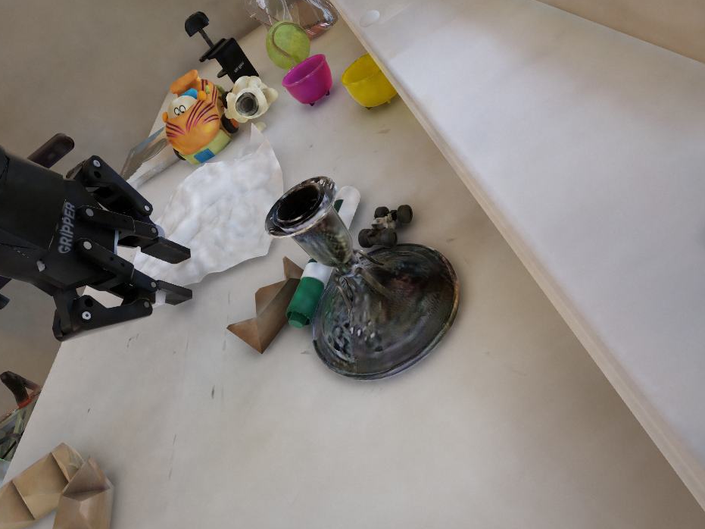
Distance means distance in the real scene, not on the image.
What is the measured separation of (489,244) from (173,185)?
46.7cm

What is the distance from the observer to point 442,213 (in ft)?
0.93

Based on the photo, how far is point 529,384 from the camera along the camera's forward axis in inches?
7.44

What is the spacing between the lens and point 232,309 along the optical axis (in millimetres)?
329

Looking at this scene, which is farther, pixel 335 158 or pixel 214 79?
pixel 214 79

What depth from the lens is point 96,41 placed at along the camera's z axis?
92.2 cm

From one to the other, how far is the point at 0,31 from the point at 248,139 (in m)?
0.77

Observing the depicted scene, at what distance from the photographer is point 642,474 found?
15.2 cm

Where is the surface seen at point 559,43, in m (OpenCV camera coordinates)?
(0.101, -0.107, 0.209)

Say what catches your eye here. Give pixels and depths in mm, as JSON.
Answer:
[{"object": "brown faceted block", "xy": [7, 515], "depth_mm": 277}, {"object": "dark metal candle holder", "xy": [400, 317], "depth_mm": 226}, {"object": "brown angular strip", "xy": [88, 526], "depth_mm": 240}, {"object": "orange toy car", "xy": [192, 125], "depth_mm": 540}, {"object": "yellow green tennis ball", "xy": [280, 43], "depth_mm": 583}, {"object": "magenta plastic cup", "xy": [316, 73], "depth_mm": 478}]

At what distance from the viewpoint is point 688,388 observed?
99 millimetres

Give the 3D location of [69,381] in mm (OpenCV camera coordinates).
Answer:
(-257, 106, 380)

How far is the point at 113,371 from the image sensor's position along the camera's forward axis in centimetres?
35.5

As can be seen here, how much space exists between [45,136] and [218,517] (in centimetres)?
114.8

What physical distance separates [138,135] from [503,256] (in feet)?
3.56

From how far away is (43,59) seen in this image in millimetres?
925

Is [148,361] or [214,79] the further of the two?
[214,79]

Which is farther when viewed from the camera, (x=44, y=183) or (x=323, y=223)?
(x=44, y=183)
